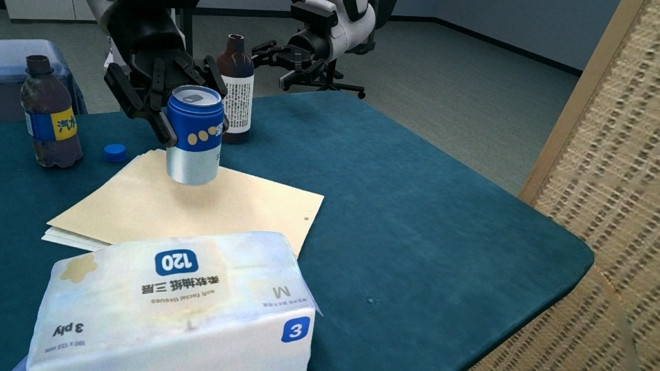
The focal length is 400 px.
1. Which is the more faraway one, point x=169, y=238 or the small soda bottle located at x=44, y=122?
The small soda bottle located at x=44, y=122.
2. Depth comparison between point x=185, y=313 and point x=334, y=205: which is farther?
Point x=334, y=205.
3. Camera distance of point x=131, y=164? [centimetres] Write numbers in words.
Sixty-two centimetres.
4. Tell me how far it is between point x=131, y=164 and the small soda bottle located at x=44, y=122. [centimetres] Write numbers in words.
Twelve centimetres.
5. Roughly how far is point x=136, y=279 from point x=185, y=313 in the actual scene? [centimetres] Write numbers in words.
Five centimetres.
